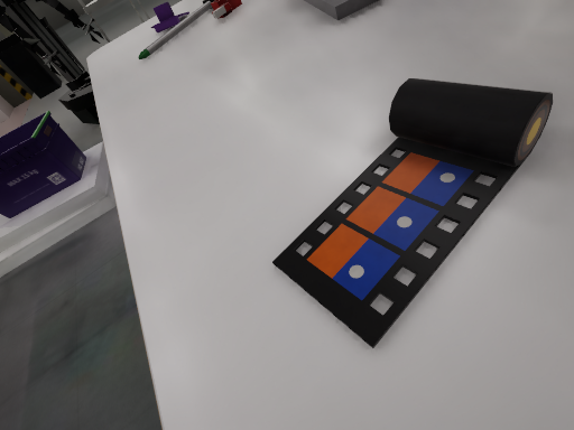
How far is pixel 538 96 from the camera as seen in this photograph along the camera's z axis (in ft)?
0.309

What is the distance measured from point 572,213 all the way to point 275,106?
163 millimetres

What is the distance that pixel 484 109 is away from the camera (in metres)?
0.101

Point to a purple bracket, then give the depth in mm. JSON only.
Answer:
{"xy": [164, 21], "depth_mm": 521}

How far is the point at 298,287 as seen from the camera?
0.358 feet

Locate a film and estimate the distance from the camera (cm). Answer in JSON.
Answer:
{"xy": [371, 244], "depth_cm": 10.7}

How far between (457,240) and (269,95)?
6.59 inches

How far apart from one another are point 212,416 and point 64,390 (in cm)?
137.5

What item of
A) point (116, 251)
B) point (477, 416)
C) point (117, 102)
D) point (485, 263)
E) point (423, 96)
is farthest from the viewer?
point (116, 251)

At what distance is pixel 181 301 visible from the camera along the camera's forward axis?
0.407 feet

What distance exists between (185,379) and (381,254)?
7.8 cm

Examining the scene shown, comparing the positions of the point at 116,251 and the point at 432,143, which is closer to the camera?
the point at 432,143

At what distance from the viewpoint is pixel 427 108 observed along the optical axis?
0.376 ft

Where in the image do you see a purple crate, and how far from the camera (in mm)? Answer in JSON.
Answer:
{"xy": [36, 138], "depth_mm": 1613}

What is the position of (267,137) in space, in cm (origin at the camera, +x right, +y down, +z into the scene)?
(-1.2, -4.7, 18.3)

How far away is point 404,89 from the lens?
0.402 ft

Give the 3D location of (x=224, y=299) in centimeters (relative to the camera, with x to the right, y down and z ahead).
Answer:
(-2.4, 3.3, 11.7)

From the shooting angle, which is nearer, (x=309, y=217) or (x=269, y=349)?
(x=269, y=349)

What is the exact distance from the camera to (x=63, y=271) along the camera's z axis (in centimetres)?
156.1

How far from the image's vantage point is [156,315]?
0.407 ft
